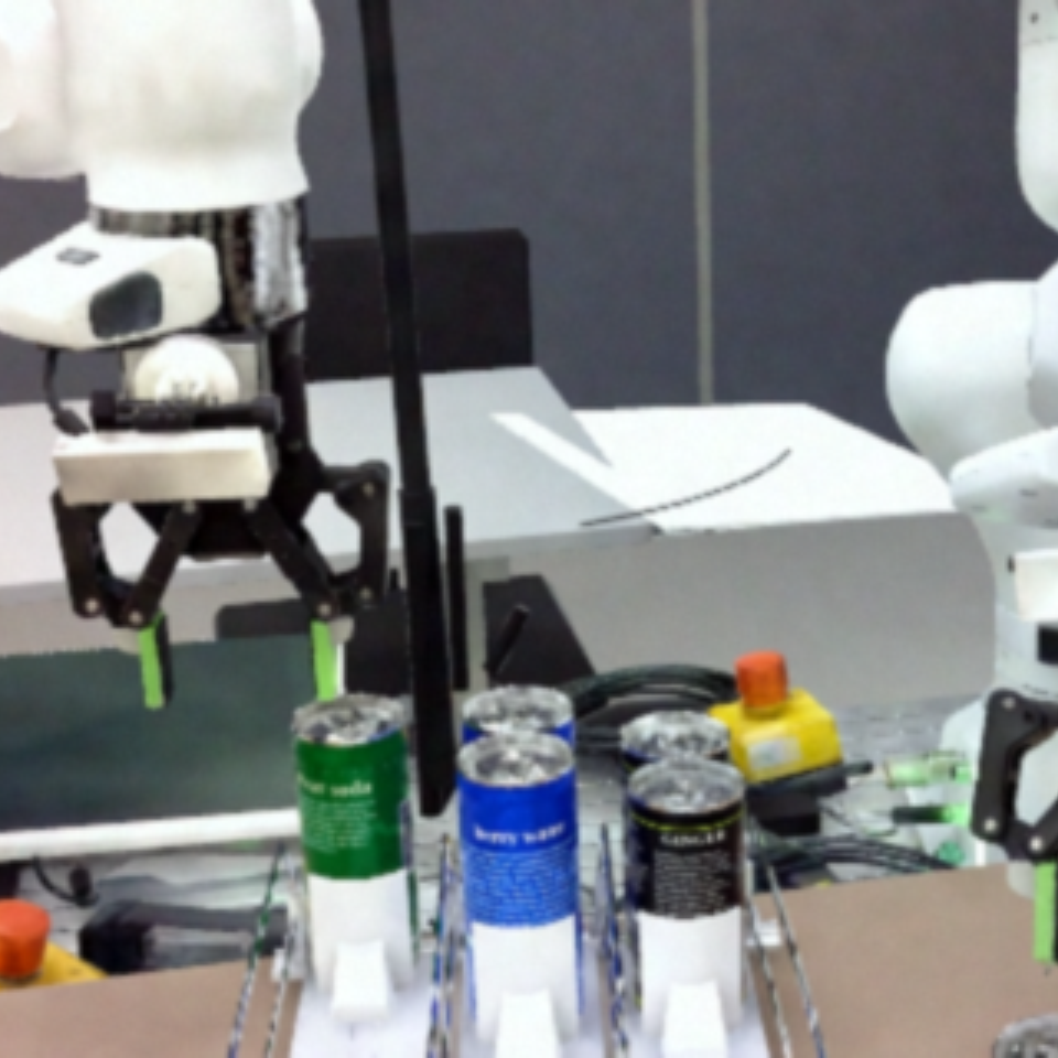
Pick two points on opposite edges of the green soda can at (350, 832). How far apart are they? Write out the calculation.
Physical span ≈ 5.1 cm
Edge pixels: (301, 836), (412, 829)
Apparent span = √((412 - 301)² + (836 - 829)²) = 111 px
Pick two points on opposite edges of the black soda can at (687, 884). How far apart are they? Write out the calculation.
Physical span ≈ 5.1 cm
Edge pixels: (632, 884), (747, 884)
Apparent span = 747 - 632 = 115 px
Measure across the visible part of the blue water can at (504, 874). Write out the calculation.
Physical span ≈ 5.0 cm
Edge pixels: (463, 877), (577, 871)
Apparent span = √((577 - 463)² + (877 - 871)²) = 114 px
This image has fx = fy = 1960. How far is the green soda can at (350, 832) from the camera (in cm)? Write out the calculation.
Distance from the camera = focal length × physical span / apparent span = 1960 × 5.1 / 111 = 90.1 cm
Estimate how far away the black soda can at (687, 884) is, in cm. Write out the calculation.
Distance from the camera = focal length × physical span / apparent span = 1960 × 5.1 / 115 = 86.9 cm
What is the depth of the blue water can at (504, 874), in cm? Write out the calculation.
Distance from the camera = focal length × physical span / apparent span = 1960 × 5.0 / 114 = 86.0 cm
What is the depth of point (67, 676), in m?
1.537
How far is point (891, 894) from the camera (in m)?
1.026
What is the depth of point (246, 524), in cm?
84.0
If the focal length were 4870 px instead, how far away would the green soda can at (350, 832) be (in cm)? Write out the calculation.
Distance from the camera = focal length × physical span / apparent span = 4870 × 5.1 / 111 = 223.8 cm
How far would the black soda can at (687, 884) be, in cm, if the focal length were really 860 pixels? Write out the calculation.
Distance from the camera = focal length × physical span / apparent span = 860 × 5.1 / 115 = 38.1 cm
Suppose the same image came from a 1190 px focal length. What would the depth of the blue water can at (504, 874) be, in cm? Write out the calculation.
Distance from the camera = focal length × physical span / apparent span = 1190 × 5.0 / 114 = 52.2 cm
